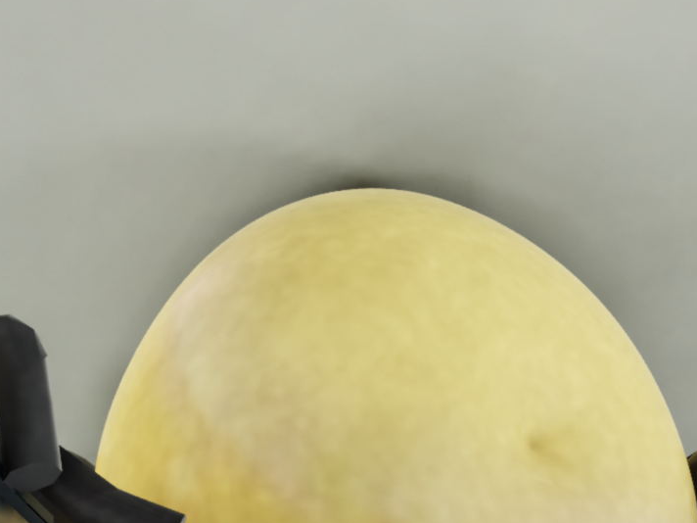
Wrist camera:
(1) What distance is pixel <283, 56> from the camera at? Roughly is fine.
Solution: Looks like 0.13 metres.
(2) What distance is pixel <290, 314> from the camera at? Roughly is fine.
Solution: Looks like 0.10 metres.
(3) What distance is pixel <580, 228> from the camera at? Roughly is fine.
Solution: Looks like 0.15 metres.
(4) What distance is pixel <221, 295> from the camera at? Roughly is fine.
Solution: Looks like 0.11 metres.
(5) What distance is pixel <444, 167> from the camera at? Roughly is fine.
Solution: Looks like 0.14 metres.
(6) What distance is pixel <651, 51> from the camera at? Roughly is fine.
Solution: Looks like 0.14 metres.
